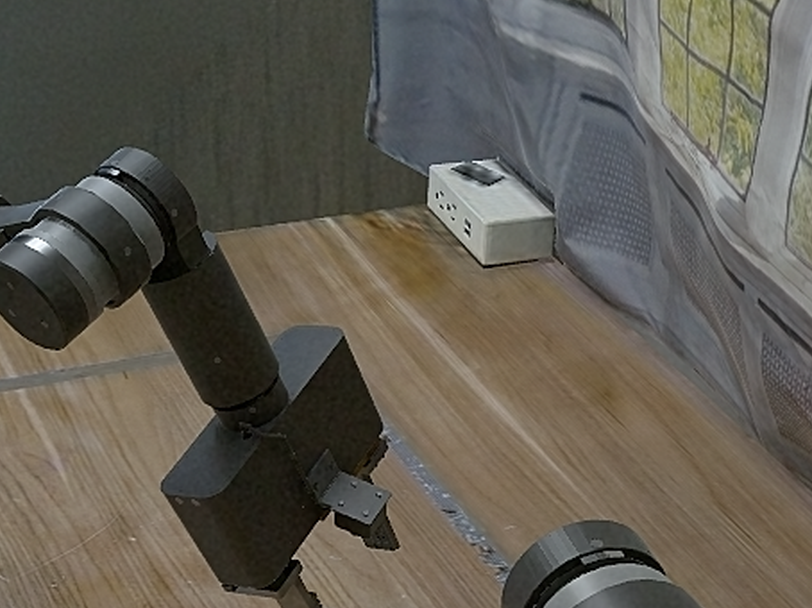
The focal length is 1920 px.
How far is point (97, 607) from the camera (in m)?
1.29
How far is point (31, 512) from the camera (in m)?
1.38
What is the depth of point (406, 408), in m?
1.55
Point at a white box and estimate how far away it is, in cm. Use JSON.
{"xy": [507, 210], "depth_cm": 177.5}
